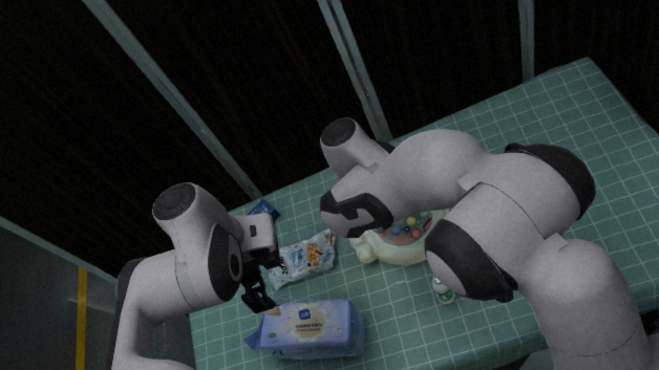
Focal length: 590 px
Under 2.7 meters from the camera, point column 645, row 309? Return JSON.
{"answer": true}
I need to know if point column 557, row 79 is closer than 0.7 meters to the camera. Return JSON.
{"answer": false}
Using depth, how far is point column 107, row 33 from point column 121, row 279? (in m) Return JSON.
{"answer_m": 0.79}
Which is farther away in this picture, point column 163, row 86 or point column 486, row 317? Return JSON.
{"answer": "point column 163, row 86"}
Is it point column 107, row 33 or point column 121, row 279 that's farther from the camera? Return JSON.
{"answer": "point column 107, row 33"}
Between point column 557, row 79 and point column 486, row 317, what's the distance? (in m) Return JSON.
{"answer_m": 0.65}
